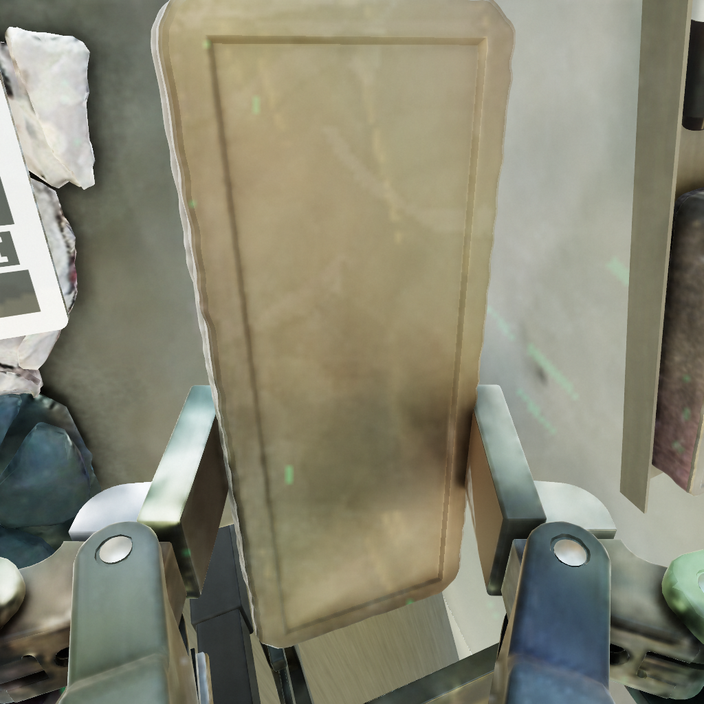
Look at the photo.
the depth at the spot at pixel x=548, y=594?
Depth: 7.6 cm.
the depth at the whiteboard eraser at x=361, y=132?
Depth: 7.9 cm.
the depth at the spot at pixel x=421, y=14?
Depth: 7.4 cm.
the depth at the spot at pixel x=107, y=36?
Depth: 24.0 cm.
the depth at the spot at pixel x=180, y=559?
Depth: 9.4 cm.
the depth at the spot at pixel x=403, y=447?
Depth: 11.1 cm.
